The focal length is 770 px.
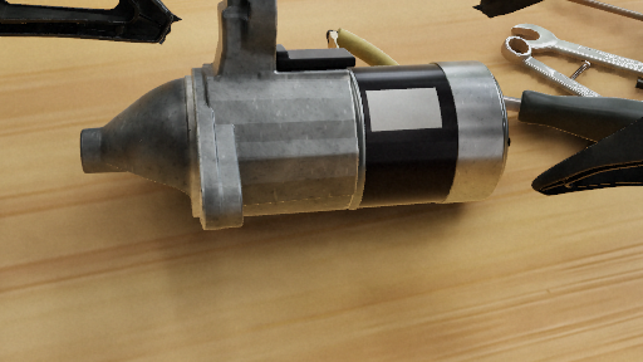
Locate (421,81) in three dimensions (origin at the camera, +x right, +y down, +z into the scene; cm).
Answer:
(4.6, -4.6, 35.2)

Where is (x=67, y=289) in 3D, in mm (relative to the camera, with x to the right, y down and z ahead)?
(-113, 48, 341)

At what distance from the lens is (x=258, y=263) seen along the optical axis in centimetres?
35.9

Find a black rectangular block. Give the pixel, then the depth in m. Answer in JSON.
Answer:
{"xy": [286, 63], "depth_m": 0.341}

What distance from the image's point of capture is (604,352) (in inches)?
13.27

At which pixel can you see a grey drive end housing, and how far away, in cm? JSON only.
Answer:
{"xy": [280, 142], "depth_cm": 32.8}

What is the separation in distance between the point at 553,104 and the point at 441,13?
12.8 cm

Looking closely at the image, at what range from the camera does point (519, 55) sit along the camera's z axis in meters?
0.476

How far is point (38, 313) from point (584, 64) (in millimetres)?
349

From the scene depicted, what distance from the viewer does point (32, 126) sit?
41.4 cm

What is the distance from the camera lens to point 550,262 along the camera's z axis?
37.1 centimetres

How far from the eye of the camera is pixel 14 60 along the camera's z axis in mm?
453

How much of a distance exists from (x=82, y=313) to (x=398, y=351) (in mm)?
138

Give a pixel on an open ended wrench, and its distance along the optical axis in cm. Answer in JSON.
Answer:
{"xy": [594, 55], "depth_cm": 48.7}

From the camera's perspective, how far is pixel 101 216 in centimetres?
37.3

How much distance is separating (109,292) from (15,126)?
5.03 inches

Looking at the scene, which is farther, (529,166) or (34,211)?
(529,166)

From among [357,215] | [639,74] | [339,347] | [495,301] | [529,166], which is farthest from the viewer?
[639,74]

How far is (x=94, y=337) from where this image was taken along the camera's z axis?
32.5 cm

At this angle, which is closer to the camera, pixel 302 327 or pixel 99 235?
pixel 302 327
